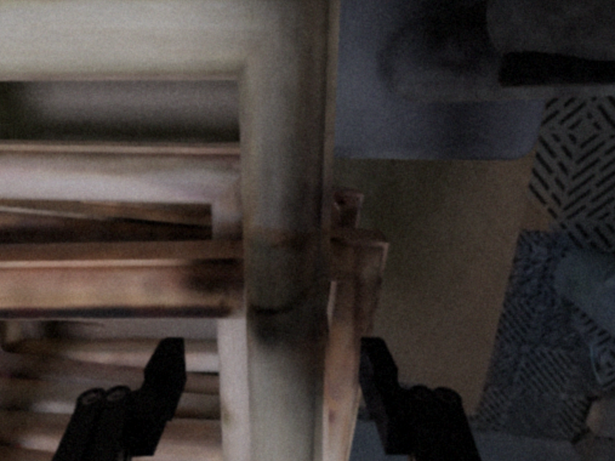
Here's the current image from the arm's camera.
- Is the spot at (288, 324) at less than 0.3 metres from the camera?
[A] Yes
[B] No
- A
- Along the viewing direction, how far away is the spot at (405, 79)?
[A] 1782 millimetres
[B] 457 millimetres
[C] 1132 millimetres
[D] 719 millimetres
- D
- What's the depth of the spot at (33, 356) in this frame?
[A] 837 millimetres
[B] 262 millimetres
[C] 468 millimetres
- C
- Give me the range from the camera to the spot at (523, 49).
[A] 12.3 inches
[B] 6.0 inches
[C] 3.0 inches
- A
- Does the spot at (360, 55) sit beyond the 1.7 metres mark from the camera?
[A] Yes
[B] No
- B
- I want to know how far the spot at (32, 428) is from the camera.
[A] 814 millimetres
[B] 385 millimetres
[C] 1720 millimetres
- B
